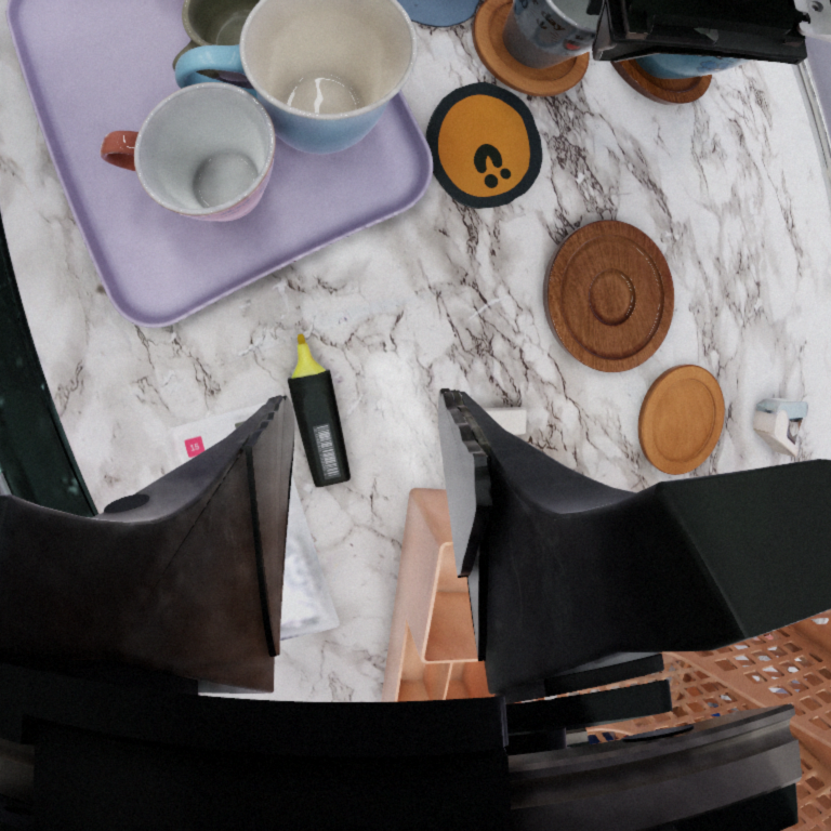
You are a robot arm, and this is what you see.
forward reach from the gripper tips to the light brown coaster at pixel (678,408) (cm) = 12.6
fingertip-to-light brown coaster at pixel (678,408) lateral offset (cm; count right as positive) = 23.3
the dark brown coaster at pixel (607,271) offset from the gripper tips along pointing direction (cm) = 19.3
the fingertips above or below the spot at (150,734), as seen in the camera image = above
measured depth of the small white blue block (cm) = 40.3
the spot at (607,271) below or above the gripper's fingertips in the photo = above
